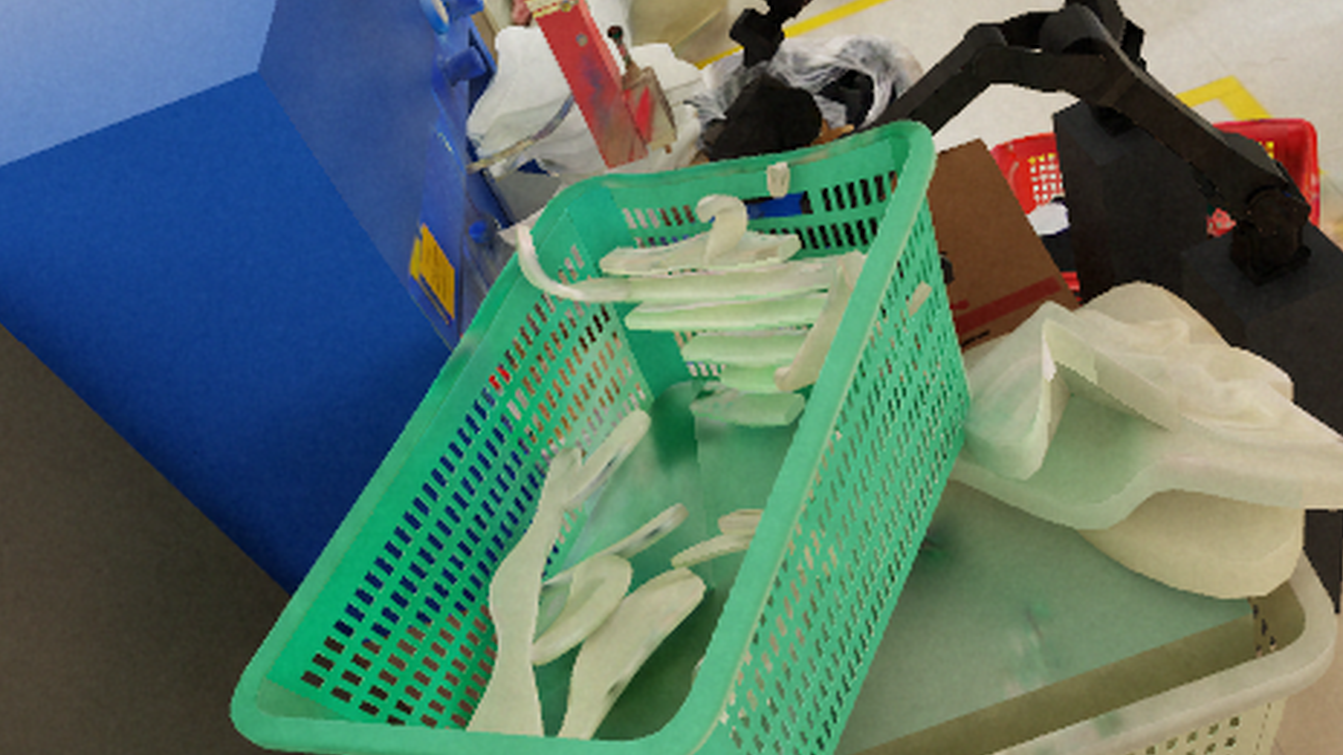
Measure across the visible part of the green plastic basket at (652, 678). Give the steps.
Real size ≈ 43.1 cm
Edges: (440, 372), (911, 567)
Size in the image = sqrt((911 - 440)^2 + (567 - 372)^2) = 510 px
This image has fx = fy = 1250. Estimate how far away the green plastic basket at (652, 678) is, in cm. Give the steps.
Distance = focal length * real size / size in the image = 1250 * 43.1 / 510 = 105.6 cm
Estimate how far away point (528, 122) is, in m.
1.60
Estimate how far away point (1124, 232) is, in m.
1.65
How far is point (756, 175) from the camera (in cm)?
111.1
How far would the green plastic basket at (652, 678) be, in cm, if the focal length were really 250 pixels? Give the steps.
Distance = focal length * real size / size in the image = 250 * 43.1 / 510 = 21.1 cm
